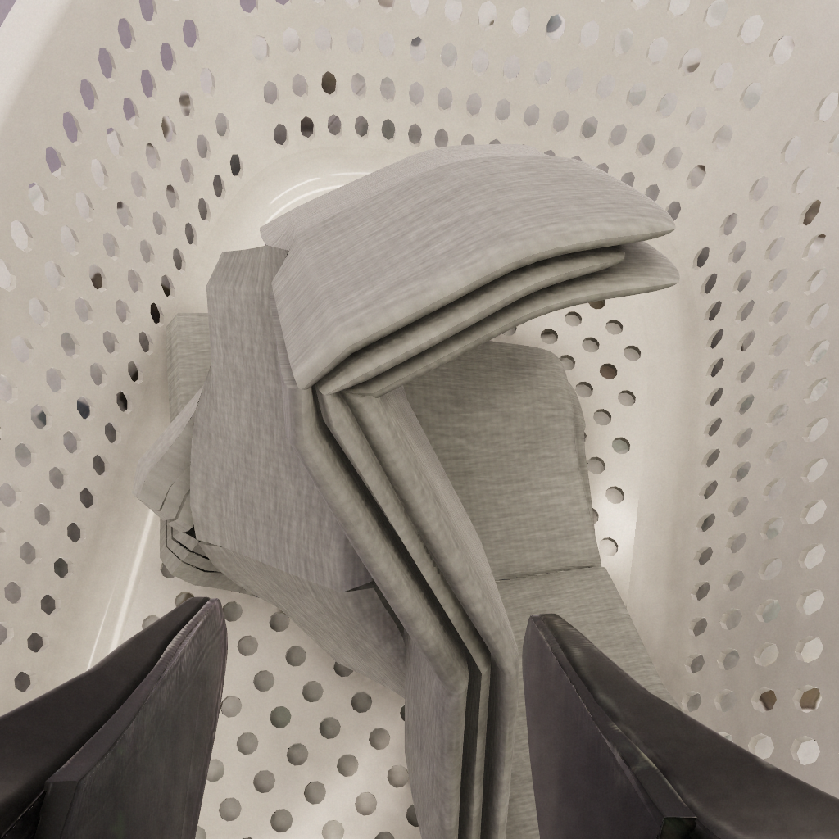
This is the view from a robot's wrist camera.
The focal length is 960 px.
Query: Which of the grey folded cloth seen at (382, 396) and the spot at pixel (265, 375) sits nearer to my fingertips? Reply in plain English.
Result: That's the grey folded cloth seen at (382, 396).
Query: does the gripper's pointing line pass within 4.7 centimetres of the spot at pixel (698, 209)
Result: no
Query: From the jaws, how far left or right is the spot at pixel (119, 564) in cm? Reply in plain English.
Result: Looks like 8 centimetres left.
